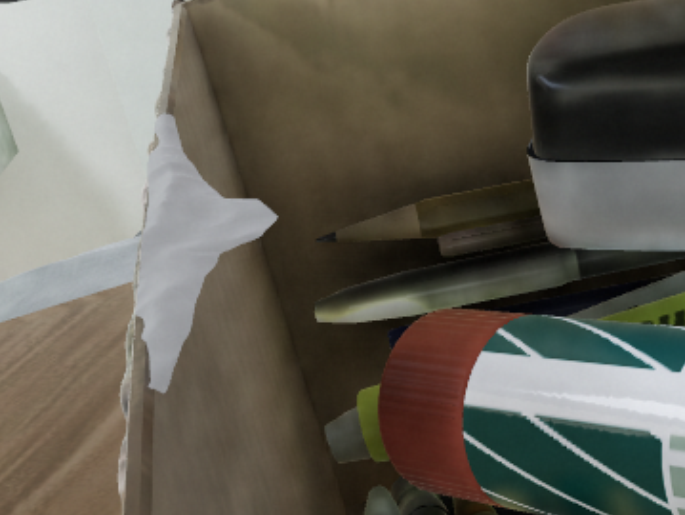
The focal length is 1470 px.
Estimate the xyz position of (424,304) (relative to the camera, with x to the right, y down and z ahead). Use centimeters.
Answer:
(1.4, 0.8, 24.5)

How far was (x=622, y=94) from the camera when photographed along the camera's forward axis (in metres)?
0.170

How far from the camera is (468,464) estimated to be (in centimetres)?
19.1

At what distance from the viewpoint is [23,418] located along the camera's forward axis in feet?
1.199

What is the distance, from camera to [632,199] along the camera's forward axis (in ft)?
0.565

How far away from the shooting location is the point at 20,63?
80.56 inches

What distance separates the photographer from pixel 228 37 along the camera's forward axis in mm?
244

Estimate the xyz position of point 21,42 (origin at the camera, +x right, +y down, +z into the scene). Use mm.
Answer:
(-441, -296, 2032)

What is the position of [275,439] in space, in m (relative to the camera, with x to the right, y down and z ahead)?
(-0.009, 0.026, 0.209)

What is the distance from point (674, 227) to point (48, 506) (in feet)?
0.639

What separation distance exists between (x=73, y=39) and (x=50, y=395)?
170.9 centimetres

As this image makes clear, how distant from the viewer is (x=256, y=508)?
174 mm

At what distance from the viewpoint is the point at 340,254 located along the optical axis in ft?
0.866

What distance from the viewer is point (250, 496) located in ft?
0.564
